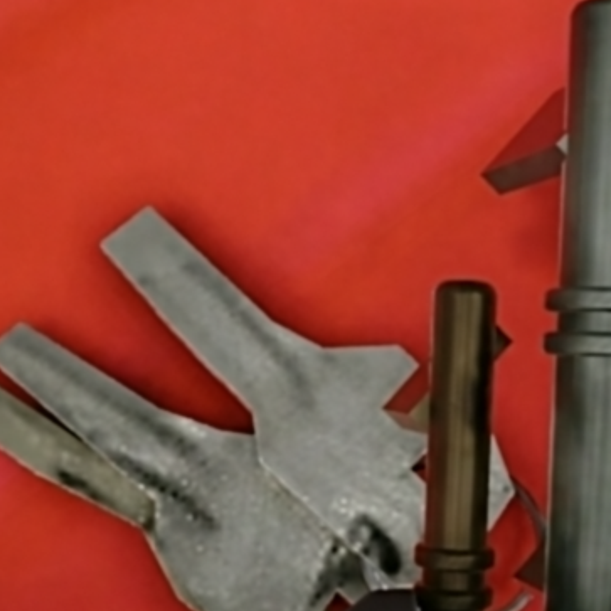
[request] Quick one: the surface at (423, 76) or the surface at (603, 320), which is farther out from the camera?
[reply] The surface at (423, 76) is the more distant one.
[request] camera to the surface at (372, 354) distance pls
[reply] The surface at (372, 354) sits about 11.6 cm away.
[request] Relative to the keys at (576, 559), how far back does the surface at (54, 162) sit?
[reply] The surface at (54, 162) is farther by 6.1 cm.
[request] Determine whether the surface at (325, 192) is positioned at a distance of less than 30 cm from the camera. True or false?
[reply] true
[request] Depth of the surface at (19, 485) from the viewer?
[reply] Looks like 11.8 cm.
